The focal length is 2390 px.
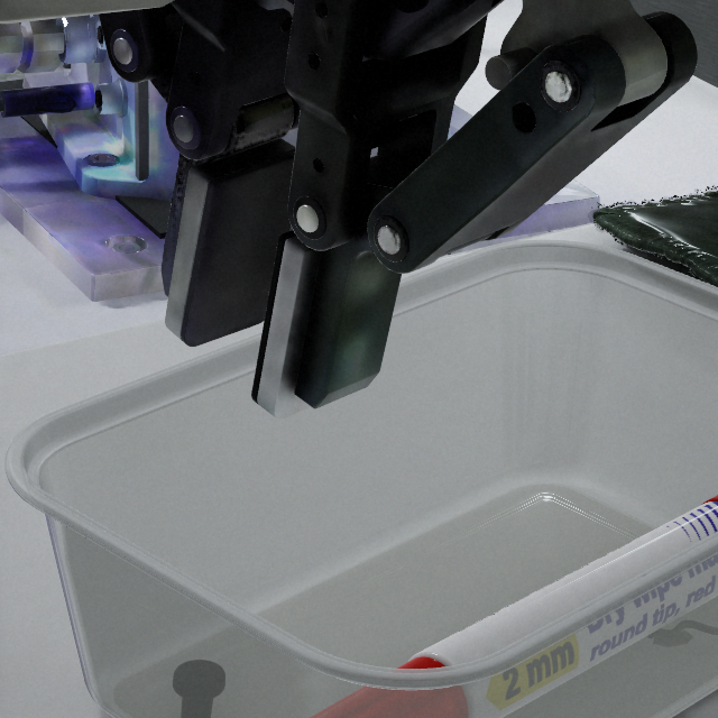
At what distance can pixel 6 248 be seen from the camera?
102.2 cm

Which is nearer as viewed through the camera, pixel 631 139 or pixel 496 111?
pixel 496 111

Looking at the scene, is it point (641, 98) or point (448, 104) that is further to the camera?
point (448, 104)

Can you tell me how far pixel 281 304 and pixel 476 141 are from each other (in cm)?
6.0

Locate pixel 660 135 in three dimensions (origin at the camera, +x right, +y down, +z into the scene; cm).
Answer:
(15.2, -11.3, 120.9)

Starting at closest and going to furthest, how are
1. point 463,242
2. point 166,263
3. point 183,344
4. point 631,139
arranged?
1. point 463,242
2. point 166,263
3. point 183,344
4. point 631,139

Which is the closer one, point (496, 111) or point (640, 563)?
point (496, 111)

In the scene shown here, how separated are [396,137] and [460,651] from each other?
104 mm

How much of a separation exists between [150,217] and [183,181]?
606mm

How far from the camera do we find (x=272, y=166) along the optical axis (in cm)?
42.0

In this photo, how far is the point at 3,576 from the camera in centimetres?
50.5

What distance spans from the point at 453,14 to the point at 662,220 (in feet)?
1.03

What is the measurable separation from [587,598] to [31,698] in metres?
0.11

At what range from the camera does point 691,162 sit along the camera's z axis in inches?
46.34

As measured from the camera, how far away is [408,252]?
0.38 m

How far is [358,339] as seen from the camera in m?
0.41

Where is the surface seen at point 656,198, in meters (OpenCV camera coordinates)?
(0.141, -0.076, 1.129)

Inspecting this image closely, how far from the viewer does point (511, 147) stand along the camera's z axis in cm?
35.6

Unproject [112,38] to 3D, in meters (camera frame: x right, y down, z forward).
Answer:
(-0.043, -0.056, 0.415)

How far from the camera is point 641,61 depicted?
348mm

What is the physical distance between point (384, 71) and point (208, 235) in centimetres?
4.9

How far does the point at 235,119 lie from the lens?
0.41 metres

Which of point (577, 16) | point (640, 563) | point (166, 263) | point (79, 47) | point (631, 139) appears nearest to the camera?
point (577, 16)
